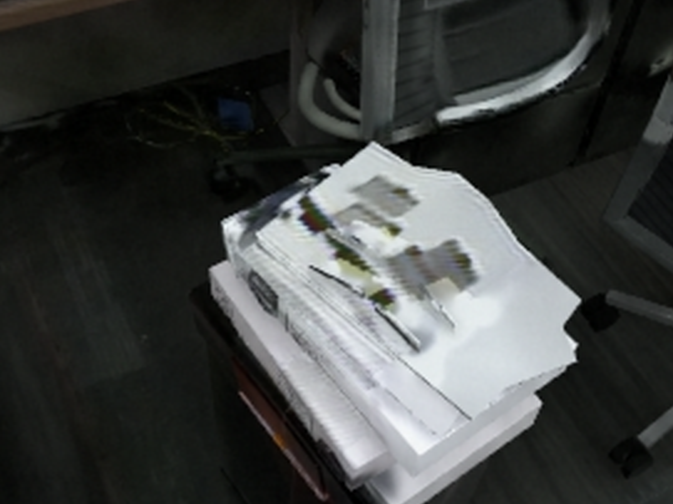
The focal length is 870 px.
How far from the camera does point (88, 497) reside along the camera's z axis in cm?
141.8

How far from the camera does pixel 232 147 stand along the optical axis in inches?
76.62

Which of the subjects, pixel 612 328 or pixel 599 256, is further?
pixel 599 256

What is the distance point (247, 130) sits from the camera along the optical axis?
1982 mm

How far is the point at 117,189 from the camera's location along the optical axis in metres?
1.85

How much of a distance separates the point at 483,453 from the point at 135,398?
81.6cm

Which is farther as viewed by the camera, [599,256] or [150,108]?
[150,108]

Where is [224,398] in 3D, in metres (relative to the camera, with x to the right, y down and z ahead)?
(-0.156, 0.205, 1.208)

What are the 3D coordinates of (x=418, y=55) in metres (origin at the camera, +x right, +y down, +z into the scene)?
(0.114, -0.272, 1.210)

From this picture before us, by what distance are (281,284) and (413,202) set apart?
0.579 ft

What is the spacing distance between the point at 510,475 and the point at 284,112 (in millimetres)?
965

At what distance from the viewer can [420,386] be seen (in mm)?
795

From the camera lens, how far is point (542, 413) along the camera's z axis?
1558mm

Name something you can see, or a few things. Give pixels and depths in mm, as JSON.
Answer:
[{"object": "flat carton", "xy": [338, 368], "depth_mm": 829}, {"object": "printed sheet", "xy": [413, 244], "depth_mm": 895}]

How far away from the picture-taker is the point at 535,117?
1714 mm

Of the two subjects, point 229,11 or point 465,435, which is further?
point 229,11

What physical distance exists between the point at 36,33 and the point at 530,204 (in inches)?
42.59

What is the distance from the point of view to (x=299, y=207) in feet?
3.02
